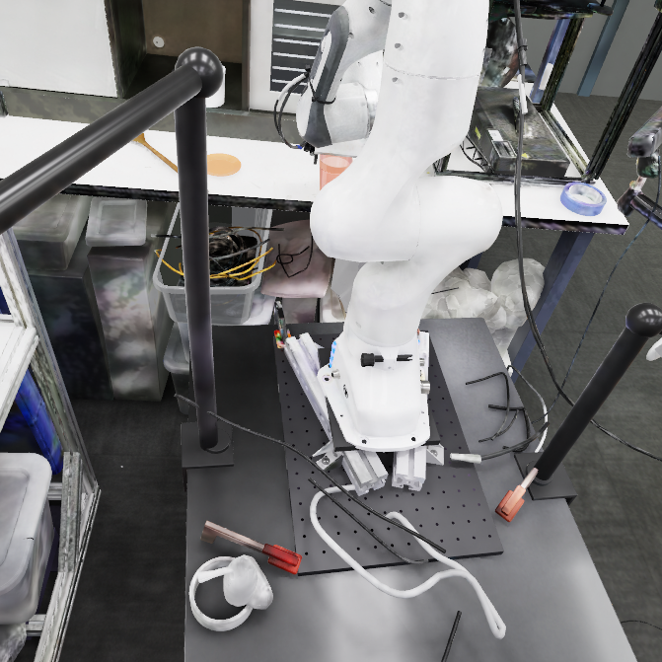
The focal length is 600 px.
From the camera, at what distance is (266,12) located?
127.8 cm

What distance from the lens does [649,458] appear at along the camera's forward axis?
2.051 m

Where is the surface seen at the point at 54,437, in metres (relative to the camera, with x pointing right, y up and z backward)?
(-0.771, -0.297, -1.672)

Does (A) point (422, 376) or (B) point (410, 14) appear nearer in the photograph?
(B) point (410, 14)

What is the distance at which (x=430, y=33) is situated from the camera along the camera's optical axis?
0.607 metres

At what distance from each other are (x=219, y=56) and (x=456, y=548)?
1365 millimetres

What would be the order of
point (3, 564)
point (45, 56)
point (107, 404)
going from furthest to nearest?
point (107, 404)
point (45, 56)
point (3, 564)

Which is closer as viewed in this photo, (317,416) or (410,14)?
(410,14)

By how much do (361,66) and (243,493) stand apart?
0.724m

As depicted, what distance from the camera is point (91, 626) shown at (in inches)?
59.10

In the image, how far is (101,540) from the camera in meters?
1.649

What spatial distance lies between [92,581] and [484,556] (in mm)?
1128

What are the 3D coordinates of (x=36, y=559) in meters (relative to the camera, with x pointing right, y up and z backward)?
(-0.672, -0.521, -1.372)

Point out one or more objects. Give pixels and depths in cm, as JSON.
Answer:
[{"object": "blue tape roll", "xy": [600, 199], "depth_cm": 144.0}]

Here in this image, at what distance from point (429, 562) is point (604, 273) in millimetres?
2218

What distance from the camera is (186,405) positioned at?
1.905m

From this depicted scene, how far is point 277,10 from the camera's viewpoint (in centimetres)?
128.1

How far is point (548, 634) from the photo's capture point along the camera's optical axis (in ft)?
2.751
